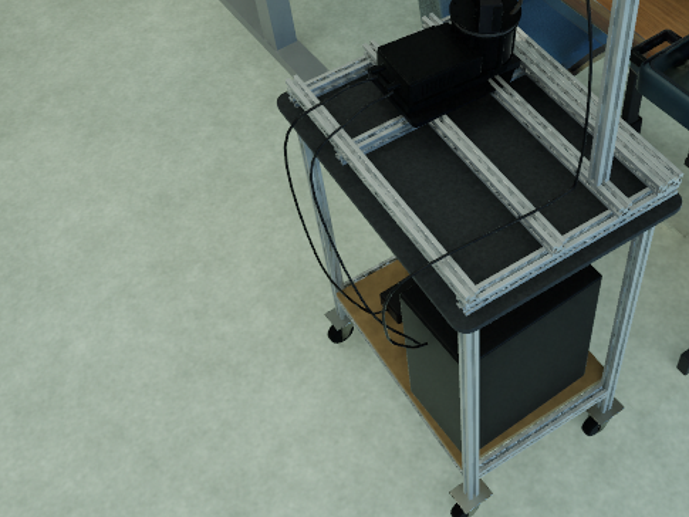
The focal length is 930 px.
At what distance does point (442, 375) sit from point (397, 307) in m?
0.300

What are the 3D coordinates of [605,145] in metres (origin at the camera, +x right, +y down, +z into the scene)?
(0.318, -0.137, 1.110)

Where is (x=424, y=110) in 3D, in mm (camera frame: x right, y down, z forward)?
(110, -204, 1274)

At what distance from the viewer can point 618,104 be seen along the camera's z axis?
106.1 centimetres

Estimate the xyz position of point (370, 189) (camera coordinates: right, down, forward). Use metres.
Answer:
(0.034, -0.091, 1.231)

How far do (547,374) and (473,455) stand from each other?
0.175m

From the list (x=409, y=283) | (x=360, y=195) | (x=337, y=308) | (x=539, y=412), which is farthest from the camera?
(x=337, y=308)

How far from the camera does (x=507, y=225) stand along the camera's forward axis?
1141 mm

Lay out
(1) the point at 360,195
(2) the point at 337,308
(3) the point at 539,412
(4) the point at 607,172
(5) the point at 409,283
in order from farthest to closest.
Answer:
(2) the point at 337,308, (5) the point at 409,283, (3) the point at 539,412, (1) the point at 360,195, (4) the point at 607,172

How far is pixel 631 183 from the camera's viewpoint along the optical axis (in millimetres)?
1216

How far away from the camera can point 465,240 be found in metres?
1.192

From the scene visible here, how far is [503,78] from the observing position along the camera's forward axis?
4.285 ft

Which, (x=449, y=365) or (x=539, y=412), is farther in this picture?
(x=539, y=412)

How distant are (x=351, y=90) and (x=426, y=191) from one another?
23.0cm

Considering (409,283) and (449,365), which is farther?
(409,283)

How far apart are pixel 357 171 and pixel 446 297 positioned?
0.223m

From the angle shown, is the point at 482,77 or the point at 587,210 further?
the point at 482,77

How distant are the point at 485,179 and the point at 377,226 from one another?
15.5 centimetres

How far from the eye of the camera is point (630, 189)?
1211 millimetres

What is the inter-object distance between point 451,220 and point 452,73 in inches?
8.13

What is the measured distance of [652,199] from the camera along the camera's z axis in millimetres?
1172

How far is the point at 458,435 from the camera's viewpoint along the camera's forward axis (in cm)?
149.1

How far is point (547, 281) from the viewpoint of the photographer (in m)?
1.140
